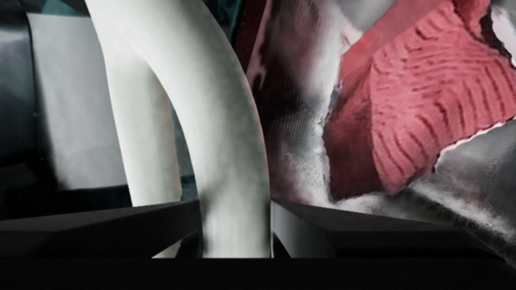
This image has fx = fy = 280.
the pink cloth seen at (459, 62) relative to gripper (centimeters; positive means right and up and forward)	14.5, 6.2, 9.8
